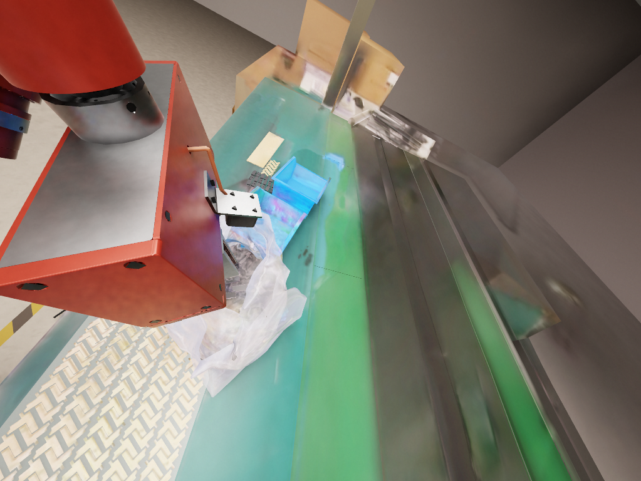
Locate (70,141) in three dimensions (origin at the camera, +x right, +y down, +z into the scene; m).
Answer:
(-0.110, -0.044, 0.085)

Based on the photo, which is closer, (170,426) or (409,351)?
(170,426)

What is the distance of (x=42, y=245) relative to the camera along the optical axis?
2.37 inches

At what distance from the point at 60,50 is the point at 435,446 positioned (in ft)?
1.982

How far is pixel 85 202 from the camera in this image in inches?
2.75

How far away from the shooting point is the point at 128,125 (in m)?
0.085

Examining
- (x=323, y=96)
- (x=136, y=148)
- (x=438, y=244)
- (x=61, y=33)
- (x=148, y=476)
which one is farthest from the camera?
(x=323, y=96)

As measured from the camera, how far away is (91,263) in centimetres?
5.9

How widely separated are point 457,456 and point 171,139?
624 millimetres

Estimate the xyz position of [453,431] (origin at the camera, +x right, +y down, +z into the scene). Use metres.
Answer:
(0.264, 0.378, 0.390)

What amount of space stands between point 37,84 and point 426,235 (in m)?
0.866

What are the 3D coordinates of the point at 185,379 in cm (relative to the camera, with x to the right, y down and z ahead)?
(-18.6, 19.0, 26.9)

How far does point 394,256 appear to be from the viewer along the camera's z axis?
0.619 meters

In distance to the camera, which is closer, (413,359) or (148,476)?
(148,476)

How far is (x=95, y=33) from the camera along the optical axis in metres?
0.064

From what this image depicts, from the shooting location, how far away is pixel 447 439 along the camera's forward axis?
37.6cm

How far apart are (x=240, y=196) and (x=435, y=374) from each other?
21.63 inches

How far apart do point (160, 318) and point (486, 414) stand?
0.657 m

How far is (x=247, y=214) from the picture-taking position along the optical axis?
0.159m

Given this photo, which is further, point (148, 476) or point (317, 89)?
point (317, 89)

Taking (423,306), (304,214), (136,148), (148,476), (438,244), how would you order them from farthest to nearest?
(438,244)
(423,306)
(304,214)
(148,476)
(136,148)

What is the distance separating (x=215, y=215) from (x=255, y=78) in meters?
1.402

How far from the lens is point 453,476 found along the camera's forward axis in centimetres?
34.6
